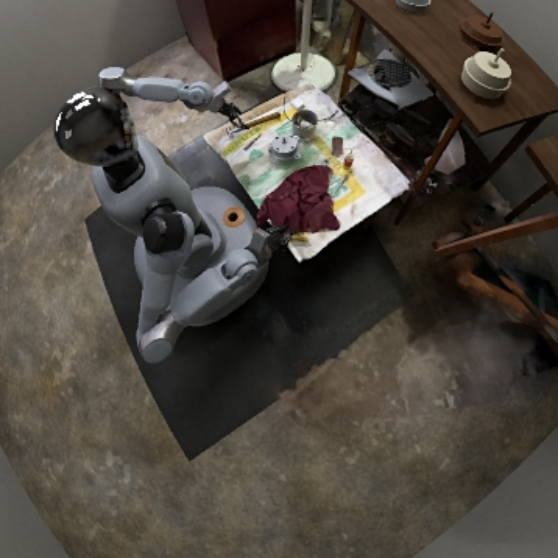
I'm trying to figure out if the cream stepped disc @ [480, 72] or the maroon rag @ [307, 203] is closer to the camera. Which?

The cream stepped disc is in front.

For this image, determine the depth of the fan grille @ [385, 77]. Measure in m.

It's 1.42 metres away.

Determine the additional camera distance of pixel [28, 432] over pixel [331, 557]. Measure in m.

It's 0.29 metres deeper.

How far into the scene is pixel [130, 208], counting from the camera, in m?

Maybe 0.86 metres.

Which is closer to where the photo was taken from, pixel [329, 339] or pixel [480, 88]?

It's pixel [480, 88].

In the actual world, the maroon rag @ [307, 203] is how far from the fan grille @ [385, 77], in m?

About 0.75 metres.

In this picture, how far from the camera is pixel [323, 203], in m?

It's about 1.32 metres away.

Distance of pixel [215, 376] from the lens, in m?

Looks like 1.59 metres.

